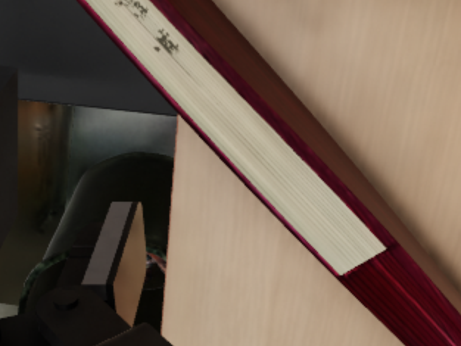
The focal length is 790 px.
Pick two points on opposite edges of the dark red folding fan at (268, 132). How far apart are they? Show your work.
True size ~ 4.3 cm
Endpoints: (229, 167), (303, 103)
Size in pixels = sqrt((303 - 229)**2 + (167 - 103)**2) = 98 px
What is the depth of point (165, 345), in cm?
13.9
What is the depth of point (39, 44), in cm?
86.6
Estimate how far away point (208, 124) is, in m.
0.314
